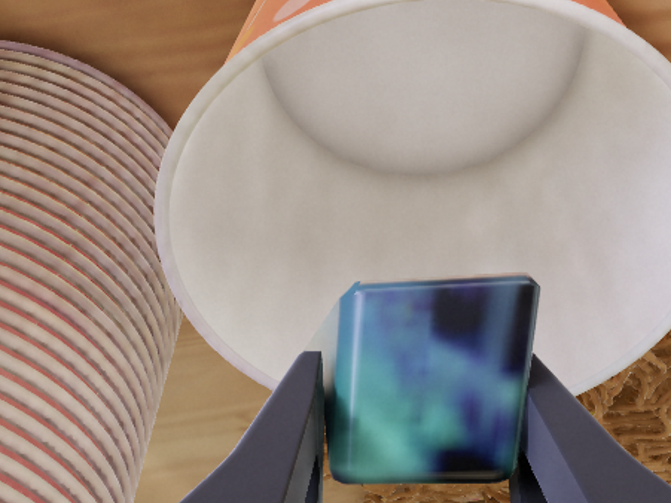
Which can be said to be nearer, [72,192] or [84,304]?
[84,304]

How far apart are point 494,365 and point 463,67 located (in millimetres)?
269

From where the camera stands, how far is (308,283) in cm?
34.4

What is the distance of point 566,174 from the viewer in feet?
1.170

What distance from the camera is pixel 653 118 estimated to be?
290 millimetres

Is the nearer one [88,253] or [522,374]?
[522,374]

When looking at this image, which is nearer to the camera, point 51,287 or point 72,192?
point 51,287

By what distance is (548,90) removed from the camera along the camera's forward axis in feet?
1.224

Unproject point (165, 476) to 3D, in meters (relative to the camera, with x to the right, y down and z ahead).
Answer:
(-0.106, 0.141, 0.574)

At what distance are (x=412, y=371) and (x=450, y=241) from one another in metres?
0.259

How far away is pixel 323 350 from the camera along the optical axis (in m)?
0.147

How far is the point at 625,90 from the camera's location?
1.036 ft

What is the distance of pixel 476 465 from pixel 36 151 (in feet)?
0.847

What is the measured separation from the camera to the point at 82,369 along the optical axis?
294 mm

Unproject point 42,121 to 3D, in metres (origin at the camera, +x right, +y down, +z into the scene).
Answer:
(-0.109, -0.048, 0.344)

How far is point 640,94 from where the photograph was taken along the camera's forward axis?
0.299 m

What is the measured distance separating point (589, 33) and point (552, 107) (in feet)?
0.126
